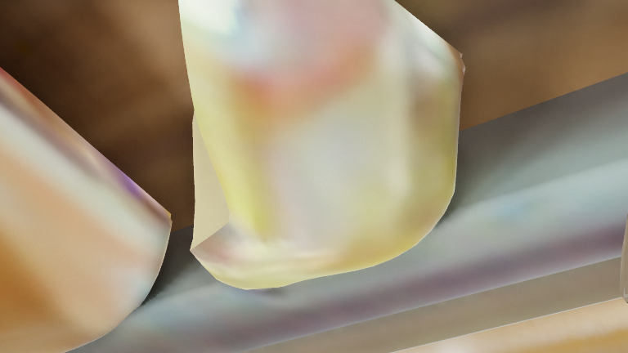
What's the depth of the spot at column 114, row 242 in this frame?

approx. 14.9 cm

The spot at column 255, row 193 is it farther from camera than the spot at column 181, row 89? True or false?

false

Tell me how much more distant the spot at column 212, row 326 is than the spot at column 459, row 72.

approx. 5.3 cm

Depth to the spot at column 240, row 15, please.

approx. 8.7 cm

I'm trying to figure out if the spot at column 464, row 225 or the small pale yellow wrapper @ column 317, row 82 is closer to the camera. Which?

the small pale yellow wrapper @ column 317, row 82

Between the spot at column 459, row 72 and the small pale yellow wrapper @ column 317, row 82, how far is it?

approx. 2.6 cm

